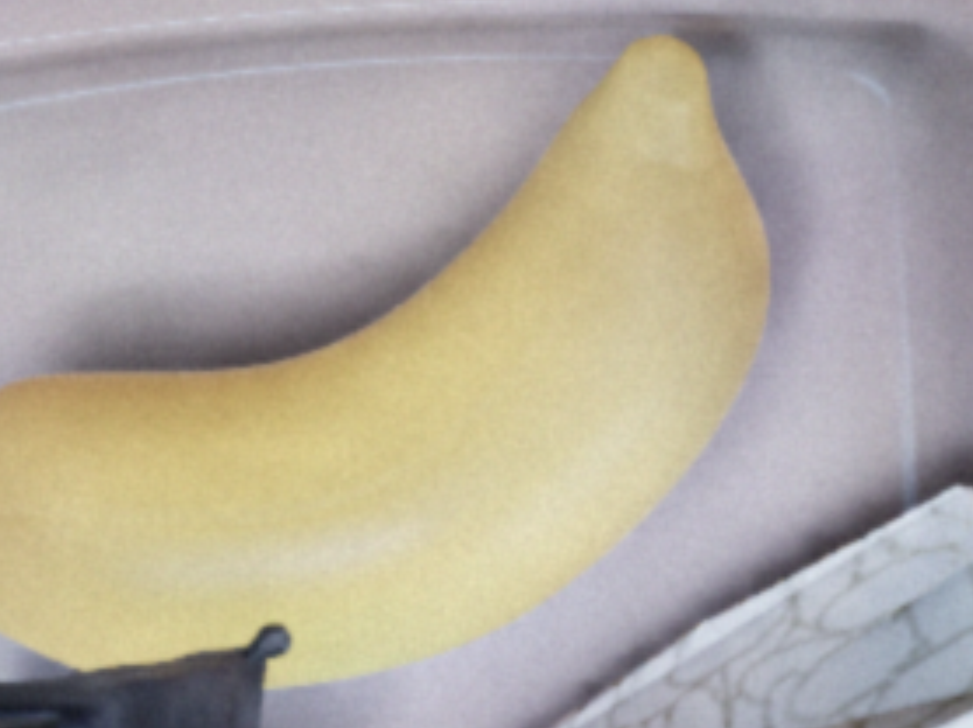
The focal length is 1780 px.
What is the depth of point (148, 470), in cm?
16.9
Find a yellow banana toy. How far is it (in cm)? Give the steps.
Pixel: (197, 523)
Endpoints: (10, 637), (762, 228)
Apparent size = √((762 - 10)² + (637 - 228)²) = 856 px
Physical size ≈ 8.4 cm
Distance = focal length · physical size / apparent size = 1780 · 8.4 / 856 = 17.5 cm
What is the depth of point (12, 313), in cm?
19.5
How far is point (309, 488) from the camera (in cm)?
16.6
